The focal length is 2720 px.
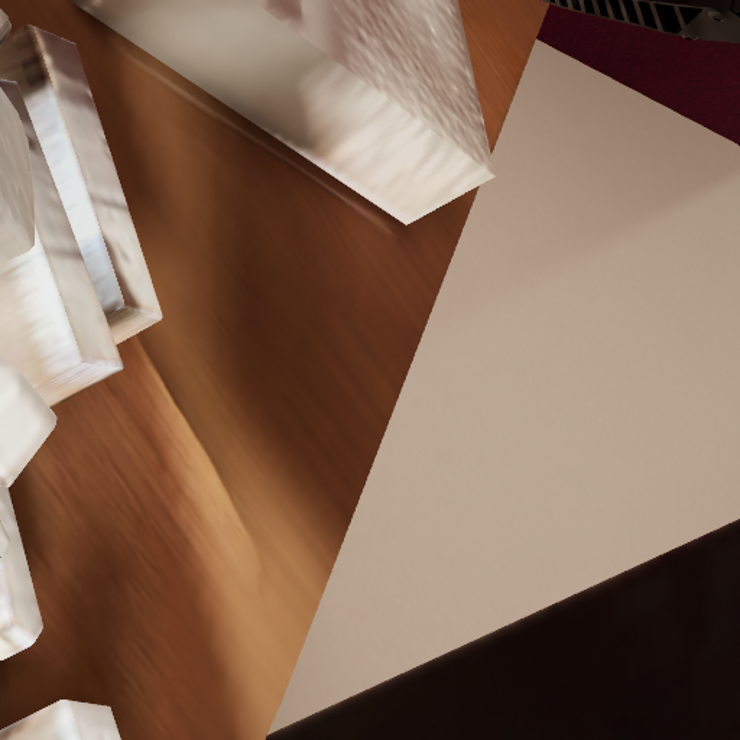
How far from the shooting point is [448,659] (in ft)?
2.944

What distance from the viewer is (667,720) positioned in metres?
0.794

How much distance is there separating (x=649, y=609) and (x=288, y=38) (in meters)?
0.271

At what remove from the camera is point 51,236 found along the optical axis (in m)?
0.506

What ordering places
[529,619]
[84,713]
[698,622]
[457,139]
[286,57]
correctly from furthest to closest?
[529,619], [698,622], [457,139], [286,57], [84,713]

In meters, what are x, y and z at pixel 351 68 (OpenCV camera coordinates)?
(-0.004, -0.074, 0.665)

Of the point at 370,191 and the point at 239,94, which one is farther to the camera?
the point at 370,191

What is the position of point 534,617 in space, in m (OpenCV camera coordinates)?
(0.053, 0.081, 0.885)

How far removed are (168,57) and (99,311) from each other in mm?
152

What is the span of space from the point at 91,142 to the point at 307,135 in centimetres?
16.1

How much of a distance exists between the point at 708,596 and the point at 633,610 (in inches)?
1.16

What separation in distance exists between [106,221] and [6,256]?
6.7 cm

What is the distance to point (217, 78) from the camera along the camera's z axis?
25.84 inches

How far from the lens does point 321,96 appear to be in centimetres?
67.0

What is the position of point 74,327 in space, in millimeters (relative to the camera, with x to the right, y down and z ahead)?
(-54, -8, 498)

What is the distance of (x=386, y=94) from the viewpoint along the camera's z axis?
0.676 meters

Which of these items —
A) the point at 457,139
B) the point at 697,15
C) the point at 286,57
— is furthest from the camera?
the point at 457,139

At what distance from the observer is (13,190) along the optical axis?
0.452 metres

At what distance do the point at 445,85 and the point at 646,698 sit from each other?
0.207 m

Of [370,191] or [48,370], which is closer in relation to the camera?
[48,370]

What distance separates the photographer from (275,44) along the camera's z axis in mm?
649

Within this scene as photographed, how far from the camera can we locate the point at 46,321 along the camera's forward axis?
500mm

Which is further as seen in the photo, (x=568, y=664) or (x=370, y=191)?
(x=568, y=664)
